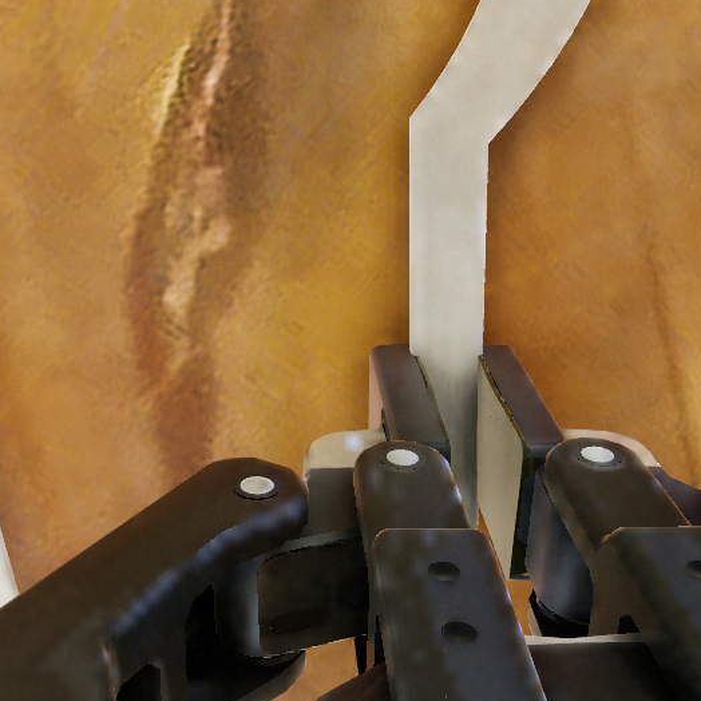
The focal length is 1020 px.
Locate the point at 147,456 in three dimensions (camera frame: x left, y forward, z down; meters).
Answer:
(0.037, 0.184, 0.019)

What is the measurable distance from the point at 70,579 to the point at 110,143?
0.099 m

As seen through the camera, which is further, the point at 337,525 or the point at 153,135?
the point at 153,135

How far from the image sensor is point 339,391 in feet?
0.615

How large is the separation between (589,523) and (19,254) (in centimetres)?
11.1

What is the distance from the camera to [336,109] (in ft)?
0.601

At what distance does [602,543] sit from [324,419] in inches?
3.30

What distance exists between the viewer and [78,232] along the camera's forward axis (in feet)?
0.586

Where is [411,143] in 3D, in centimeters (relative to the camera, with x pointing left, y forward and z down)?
(-0.9, 16.2, -3.3)

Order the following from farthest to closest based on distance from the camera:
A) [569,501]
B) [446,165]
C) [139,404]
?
[139,404] → [446,165] → [569,501]

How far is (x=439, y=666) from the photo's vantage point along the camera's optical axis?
0.086m

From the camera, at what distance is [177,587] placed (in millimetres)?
104

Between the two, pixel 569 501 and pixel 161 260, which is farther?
pixel 161 260

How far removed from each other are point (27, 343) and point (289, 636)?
0.274 feet

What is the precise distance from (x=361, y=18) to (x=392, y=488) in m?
0.098

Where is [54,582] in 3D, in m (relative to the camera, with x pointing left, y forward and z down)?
(0.030, 0.101, 0.023)

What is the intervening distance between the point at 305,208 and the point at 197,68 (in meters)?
0.031

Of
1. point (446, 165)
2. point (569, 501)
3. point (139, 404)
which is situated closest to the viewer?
point (569, 501)

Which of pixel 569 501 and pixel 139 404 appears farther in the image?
pixel 139 404

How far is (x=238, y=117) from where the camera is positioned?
0.181 m

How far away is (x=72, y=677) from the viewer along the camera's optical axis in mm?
89

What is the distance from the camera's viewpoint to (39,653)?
91mm

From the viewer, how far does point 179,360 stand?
0.601 feet
